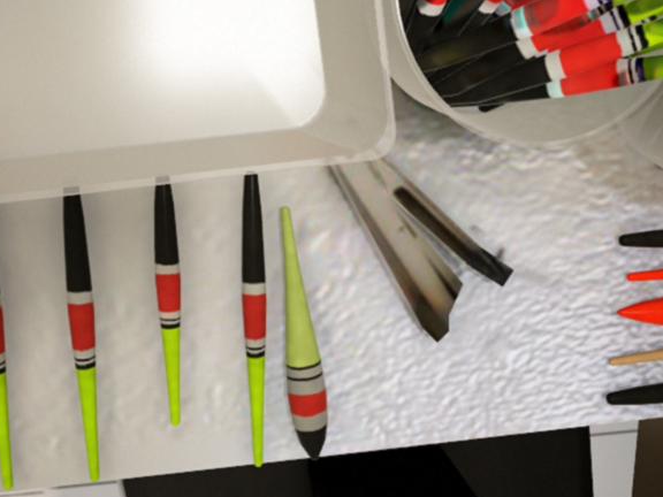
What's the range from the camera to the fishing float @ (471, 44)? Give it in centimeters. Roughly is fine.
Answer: The distance from the camera to the fishing float @ (471, 44) comes out to 27 cm.
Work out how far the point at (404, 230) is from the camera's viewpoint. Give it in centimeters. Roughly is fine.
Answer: The estimated depth of the point at (404, 230) from the camera is 31 cm.
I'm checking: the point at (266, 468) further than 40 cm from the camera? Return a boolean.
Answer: true
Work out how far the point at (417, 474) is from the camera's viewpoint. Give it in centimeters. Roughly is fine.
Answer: The point at (417, 474) appears at a camera distance of 80 cm.
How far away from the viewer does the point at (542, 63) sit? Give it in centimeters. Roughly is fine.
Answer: Seen from the camera, the point at (542, 63) lies at a depth of 27 cm.
